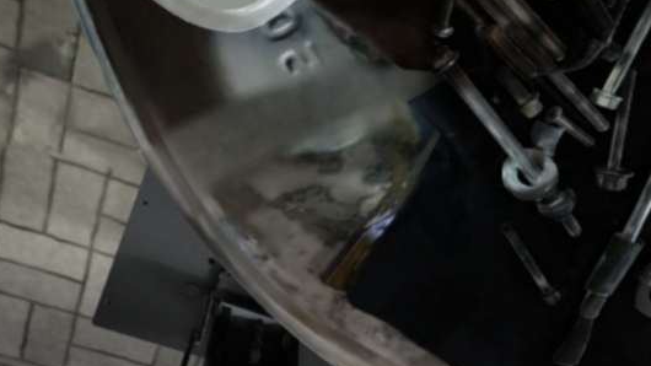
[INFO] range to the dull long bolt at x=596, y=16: 18 centimeters.
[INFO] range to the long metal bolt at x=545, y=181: 20 centimeters.
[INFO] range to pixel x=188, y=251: 85 centimeters.
